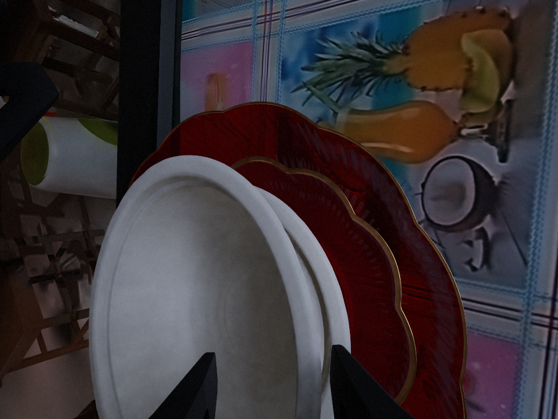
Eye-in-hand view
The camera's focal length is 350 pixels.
Prompt: So how far away from us is pixel (226, 397) in this picture? Give it in cm. A rough figure will do.
Response: around 19 cm

Prompt: What's the length of the vector from pixel (345, 330) to pixel (280, 202)? Give it in cm. A rough figure will do.
Response: around 6 cm

Prompt: Could you check if pixel (129, 281) is closer to the camera than 30 cm? Reply YES or NO.
Response: YES

